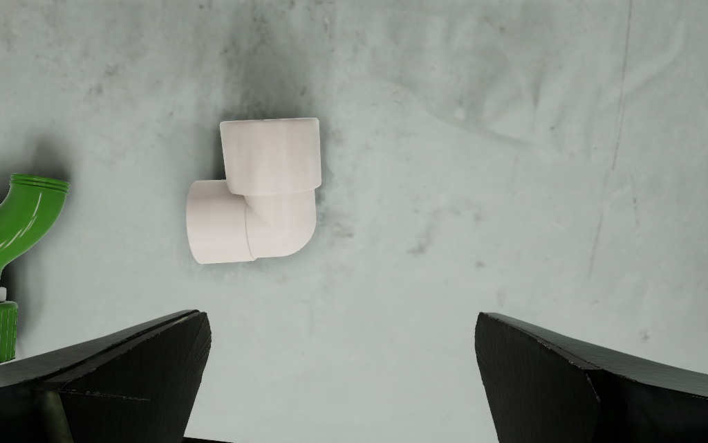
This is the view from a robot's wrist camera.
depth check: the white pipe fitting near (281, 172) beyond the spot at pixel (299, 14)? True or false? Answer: False.
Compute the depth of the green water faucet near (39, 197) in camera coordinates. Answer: Approximately 0.175 metres.
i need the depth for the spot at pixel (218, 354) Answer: I'd say 0.199 metres.
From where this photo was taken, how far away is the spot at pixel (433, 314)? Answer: The camera is 0.199 metres from the spot at pixel (433, 314).
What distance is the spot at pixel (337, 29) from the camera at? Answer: Depth: 0.189 metres.
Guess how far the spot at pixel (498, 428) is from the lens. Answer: The camera is 0.110 metres from the spot at pixel (498, 428).
